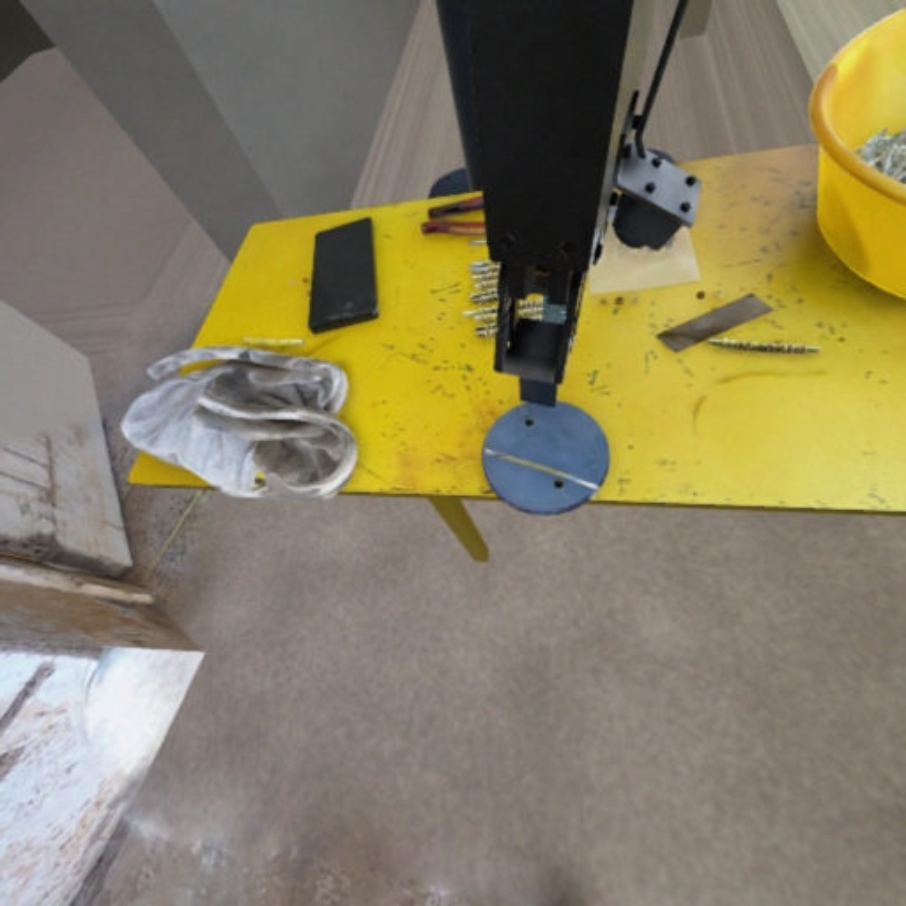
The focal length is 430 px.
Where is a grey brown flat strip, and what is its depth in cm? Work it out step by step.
Position in the image: (673, 335)
Opposite edges: (665, 343), (762, 301)
Span in pixels = sqrt((762 - 665)**2 + (343 - 301)**2) = 106 px
Actual span ~ 7.8 cm
Distance = focal length * actual span / span in pixels = 430 * 7.8 / 106 = 31.6 cm
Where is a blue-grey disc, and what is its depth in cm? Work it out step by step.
Position in the image: (531, 491)
Opposite edges: (481, 456), (608, 456)
Span in pixels = 608 - 481 = 127 px
Actual span ~ 8.7 cm
Distance = focal length * actual span / span in pixels = 430 * 8.7 / 127 = 29.5 cm
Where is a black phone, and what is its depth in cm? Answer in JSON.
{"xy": [349, 266], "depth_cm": 43.7}
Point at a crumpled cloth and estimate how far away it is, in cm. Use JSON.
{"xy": [253, 450], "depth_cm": 35.1}
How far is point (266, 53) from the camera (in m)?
1.00
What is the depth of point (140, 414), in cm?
37.7
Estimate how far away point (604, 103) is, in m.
0.11
